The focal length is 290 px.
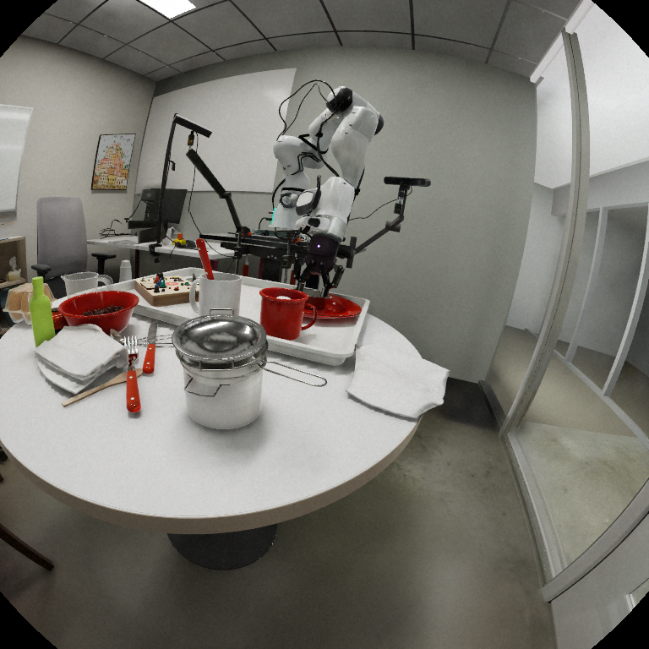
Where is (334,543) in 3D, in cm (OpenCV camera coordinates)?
(3.3, 74.8, 79.0)

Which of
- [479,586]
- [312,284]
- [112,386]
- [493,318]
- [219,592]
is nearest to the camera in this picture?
[112,386]

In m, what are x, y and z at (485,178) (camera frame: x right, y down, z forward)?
(1.194, -1.081, 1.729)

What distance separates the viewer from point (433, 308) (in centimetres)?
210.7

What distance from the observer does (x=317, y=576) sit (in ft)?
2.160

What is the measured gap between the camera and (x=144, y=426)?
25.2 cm

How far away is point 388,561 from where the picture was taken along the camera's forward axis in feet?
2.389

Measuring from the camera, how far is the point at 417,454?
1296mm

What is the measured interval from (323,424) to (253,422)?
79 mm

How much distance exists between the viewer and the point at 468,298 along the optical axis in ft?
6.597

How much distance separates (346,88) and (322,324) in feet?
2.472

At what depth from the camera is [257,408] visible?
12.00 inches

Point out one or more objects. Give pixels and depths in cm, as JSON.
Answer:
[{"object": "white napkin", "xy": [84, 346], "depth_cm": 31.8}, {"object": "wooden switch board", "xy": [177, 294], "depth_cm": 61.6}, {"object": "green bottle", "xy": [42, 309], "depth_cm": 30.0}, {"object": "white towel", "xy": [410, 376], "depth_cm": 44.2}]

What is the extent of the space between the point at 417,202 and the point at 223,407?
2085 mm

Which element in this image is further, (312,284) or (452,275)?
(452,275)

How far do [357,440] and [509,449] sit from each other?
4.995ft

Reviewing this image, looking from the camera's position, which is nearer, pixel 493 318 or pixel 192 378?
pixel 192 378

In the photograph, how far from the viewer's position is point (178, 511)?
17.3 centimetres
